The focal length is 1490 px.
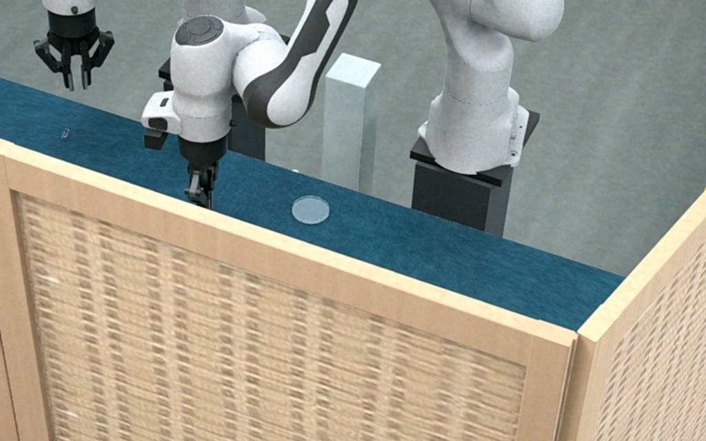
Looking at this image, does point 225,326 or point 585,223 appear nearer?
point 225,326

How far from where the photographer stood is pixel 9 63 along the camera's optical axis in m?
3.955

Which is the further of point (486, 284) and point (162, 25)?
point (162, 25)

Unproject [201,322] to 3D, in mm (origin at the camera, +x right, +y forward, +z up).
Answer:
(-117, 1152, -79)

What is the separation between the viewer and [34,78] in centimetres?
391.2

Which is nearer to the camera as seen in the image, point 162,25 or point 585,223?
point 585,223

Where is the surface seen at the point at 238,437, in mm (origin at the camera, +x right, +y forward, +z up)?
(-94, 1230, -179)

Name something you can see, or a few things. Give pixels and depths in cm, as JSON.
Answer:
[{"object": "clear round lid", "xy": [316, 207], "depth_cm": 250.2}]

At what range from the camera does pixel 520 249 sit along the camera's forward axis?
8.045ft

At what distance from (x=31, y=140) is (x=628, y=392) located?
1.648 metres

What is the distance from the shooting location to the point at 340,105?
275.0 cm

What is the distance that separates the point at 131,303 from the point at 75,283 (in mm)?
50

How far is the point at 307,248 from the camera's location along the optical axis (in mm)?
1052

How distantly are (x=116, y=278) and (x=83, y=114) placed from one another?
1541 millimetres

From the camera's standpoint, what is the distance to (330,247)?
2.434m

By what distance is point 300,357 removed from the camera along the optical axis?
113.1 cm

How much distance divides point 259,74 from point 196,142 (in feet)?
0.563

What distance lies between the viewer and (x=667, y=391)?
128.3 cm
